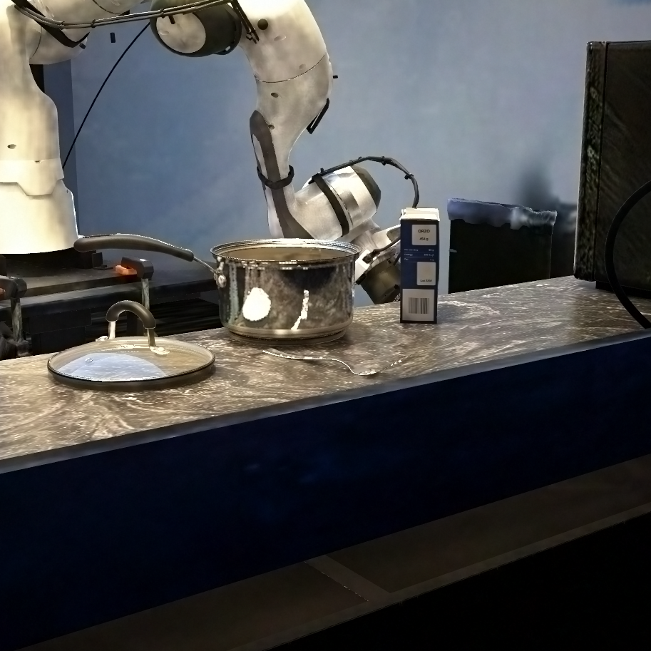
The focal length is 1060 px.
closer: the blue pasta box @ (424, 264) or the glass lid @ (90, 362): The glass lid
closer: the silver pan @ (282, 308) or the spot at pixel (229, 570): The spot at pixel (229, 570)
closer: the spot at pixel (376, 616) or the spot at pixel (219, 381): The spot at pixel (376, 616)
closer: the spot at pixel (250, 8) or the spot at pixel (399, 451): The spot at pixel (399, 451)
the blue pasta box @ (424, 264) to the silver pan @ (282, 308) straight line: 21.2cm
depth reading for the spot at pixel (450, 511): 71.5cm
